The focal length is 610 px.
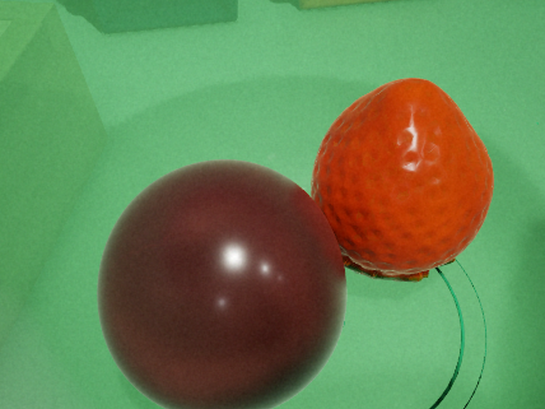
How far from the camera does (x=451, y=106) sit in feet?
0.446

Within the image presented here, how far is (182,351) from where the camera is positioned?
0.108m

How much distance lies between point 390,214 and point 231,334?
1.78 inches

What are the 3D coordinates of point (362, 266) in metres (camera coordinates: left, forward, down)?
(-0.022, 0.148, 0.015)

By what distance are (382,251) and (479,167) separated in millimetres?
28

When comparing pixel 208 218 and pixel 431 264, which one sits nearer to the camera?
pixel 208 218

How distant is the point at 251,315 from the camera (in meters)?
0.106

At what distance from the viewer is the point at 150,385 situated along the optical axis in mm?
114

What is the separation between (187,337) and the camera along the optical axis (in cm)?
10.7

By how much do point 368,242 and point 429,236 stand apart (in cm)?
1.3

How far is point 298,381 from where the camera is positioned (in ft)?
0.385

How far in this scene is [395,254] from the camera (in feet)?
0.446

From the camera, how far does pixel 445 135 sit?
5.17 inches

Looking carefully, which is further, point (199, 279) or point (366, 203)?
point (366, 203)

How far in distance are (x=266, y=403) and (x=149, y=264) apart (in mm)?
35

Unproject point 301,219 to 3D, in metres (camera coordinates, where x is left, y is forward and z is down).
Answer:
(-0.005, 0.116, 0.003)

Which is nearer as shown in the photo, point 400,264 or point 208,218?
point 208,218

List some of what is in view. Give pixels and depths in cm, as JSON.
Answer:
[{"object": "dark plum", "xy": [259, 311], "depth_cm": 10.7}, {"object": "small red fruit", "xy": [389, 171], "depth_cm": 13.0}]
